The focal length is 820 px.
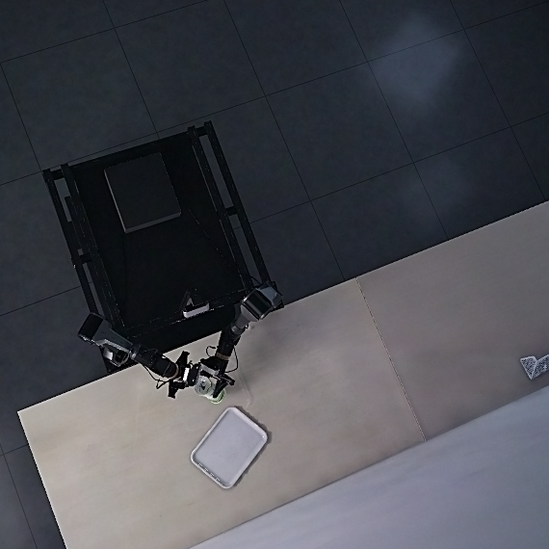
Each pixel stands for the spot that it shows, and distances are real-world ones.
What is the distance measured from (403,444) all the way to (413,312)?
525 mm

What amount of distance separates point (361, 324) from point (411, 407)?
382 mm

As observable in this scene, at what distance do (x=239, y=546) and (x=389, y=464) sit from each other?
26.96 inches

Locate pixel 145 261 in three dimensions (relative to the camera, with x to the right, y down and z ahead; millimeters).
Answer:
(-507, -51, 3233)

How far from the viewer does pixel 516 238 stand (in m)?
3.509

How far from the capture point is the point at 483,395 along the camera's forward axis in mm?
3354

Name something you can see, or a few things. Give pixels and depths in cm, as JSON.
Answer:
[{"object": "white tray", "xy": [243, 433], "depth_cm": 316.0}]

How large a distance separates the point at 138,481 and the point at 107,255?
0.865m

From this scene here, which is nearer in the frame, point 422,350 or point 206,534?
point 206,534

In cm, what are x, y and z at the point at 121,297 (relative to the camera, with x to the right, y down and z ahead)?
(-59.4, 8.8, 319.1)

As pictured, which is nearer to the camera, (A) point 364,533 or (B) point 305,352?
(A) point 364,533

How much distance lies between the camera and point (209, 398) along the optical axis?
308.2 cm

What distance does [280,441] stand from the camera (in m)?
3.184

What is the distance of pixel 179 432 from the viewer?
3123 mm

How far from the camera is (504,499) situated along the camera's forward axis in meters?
1.958

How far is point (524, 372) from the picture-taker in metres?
3.402

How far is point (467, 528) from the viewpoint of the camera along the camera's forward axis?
1844mm

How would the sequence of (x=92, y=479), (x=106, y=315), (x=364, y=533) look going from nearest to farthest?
(x=364, y=533) < (x=92, y=479) < (x=106, y=315)
